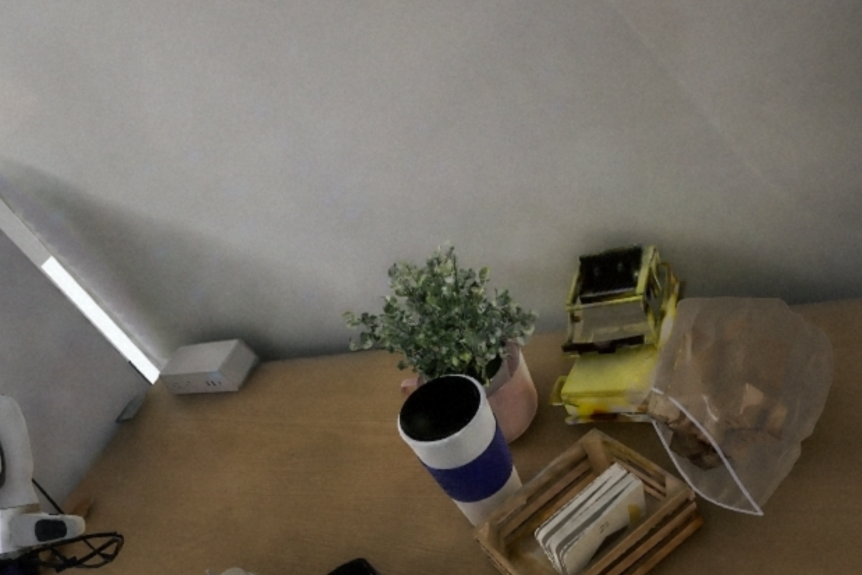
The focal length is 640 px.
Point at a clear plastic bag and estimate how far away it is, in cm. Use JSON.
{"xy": [738, 425], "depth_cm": 53.0}
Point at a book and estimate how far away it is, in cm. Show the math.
Location: (609, 521)
Edges: (555, 563), (643, 488)
Span in the image = sqrt((643 - 555)^2 + (563 - 488)^2) = 116 px
Physical span: about 9.4 cm
Distance from the camera = focal length * physical span / span in the image = 640 * 9.4 / 116 = 51.9 cm
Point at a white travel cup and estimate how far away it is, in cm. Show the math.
Location: (465, 462)
Edges: (431, 475), (497, 422)
Span in the image = sqrt((497 - 431)^2 + (475 - 422)^2) = 85 px
Physical span: about 8.1 cm
Distance from the camera = focal length * physical span / span in the image = 640 * 8.1 / 85 = 61.0 cm
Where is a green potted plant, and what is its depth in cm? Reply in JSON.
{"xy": [457, 354], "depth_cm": 69.5}
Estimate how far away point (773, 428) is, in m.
0.531
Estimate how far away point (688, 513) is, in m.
0.556
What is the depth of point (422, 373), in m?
0.761
